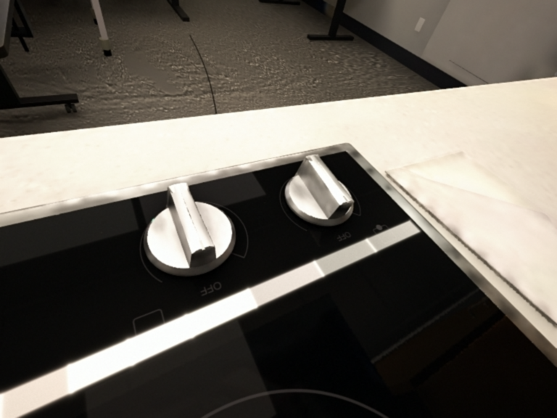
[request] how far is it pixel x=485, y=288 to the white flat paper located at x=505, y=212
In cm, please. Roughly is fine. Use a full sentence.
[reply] distance from pixel x=485, y=288 to the white flat paper located at x=505, y=212 is roughly 7 cm
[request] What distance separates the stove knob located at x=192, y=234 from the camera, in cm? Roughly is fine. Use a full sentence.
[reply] The picture puts the stove knob located at x=192, y=234 at a depth of 11 cm.
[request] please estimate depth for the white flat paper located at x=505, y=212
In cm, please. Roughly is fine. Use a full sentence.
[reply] From where the picture was taken, the white flat paper located at x=505, y=212 is about 18 cm away.
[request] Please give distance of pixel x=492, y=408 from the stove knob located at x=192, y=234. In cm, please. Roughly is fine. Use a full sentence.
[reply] The distance from pixel x=492, y=408 to the stove knob located at x=192, y=234 is 14 cm.
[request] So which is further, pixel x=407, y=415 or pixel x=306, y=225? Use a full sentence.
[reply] As for pixel x=407, y=415 and pixel x=306, y=225, the farther away is pixel x=306, y=225.
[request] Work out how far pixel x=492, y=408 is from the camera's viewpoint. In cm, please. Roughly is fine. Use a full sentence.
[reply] Pixel x=492, y=408 sits 10 cm from the camera.
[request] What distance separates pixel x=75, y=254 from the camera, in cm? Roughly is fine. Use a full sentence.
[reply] The range from the camera to pixel x=75, y=254 is 12 cm.
